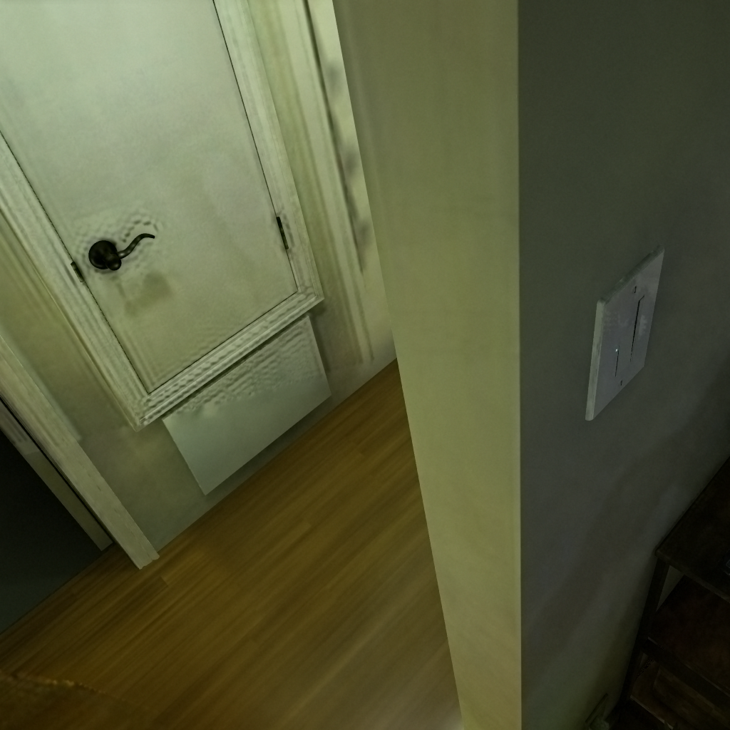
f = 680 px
Could you tell me how far apart the spot at pixel (491, 453) and the light switch at (623, 302) really are, in centimeters? Answer in JSON.
Answer:
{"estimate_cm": 15}
Which is closest to the camera between the spot at pixel (317, 693) and the spot at pixel (372, 535)? Answer in JSON.
Answer:
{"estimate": "spot at pixel (317, 693)"}
Say how much deeper the spot at pixel (708, 661) sits than the light switch at (623, 302). [centimeters] Answer in JSON.
Answer:
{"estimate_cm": 69}
For this image, is the camera closer to the spot at pixel (491, 453) or not, when compared with the spot at pixel (342, 408)? Answer in JSON.
Answer:
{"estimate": true}
Quick one: depth of the spot at pixel (47, 438), in centimeters? Answer in JSON.
Answer:
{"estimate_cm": 158}
How far away from the viewer does the spot at pixel (532, 410) sit, in centimeters? Answer in JSON.
Answer:
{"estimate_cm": 47}
How long would a straight line from the spot at pixel (317, 693) to the spot at pixel (47, 438) be, in centimeters? Answer in JSON.
Answer:
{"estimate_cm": 89}
